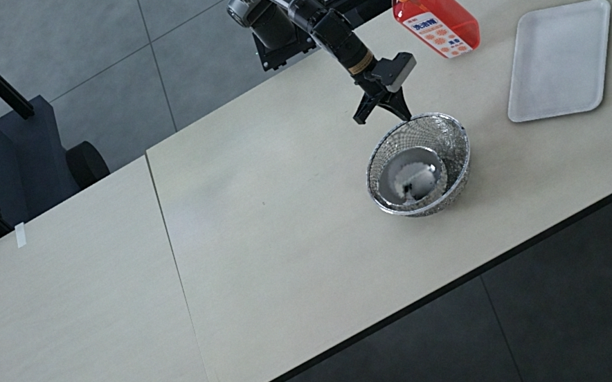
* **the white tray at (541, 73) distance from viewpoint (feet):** 14.4
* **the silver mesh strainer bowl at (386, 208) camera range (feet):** 14.1
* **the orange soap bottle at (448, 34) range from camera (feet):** 14.5
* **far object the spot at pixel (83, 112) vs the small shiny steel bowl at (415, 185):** spot at pixel (83, 112)
